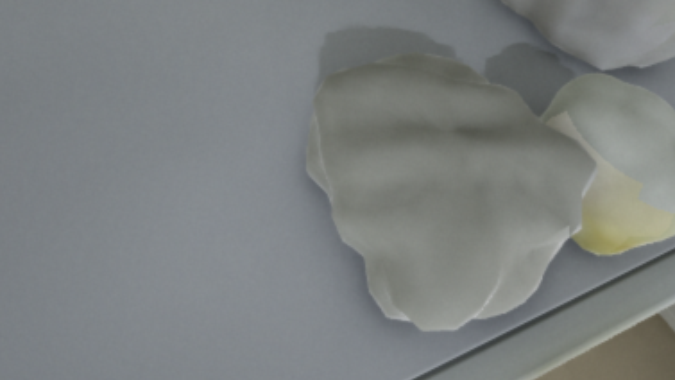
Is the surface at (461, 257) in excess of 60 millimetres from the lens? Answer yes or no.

Yes.

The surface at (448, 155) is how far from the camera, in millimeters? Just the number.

126

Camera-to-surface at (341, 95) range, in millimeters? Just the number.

140

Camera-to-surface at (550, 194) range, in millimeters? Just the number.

124

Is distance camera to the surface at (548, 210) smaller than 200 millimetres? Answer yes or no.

Yes.

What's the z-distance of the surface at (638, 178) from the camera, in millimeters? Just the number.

129

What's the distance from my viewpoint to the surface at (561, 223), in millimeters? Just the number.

121

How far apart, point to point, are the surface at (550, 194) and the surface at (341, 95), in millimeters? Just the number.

90

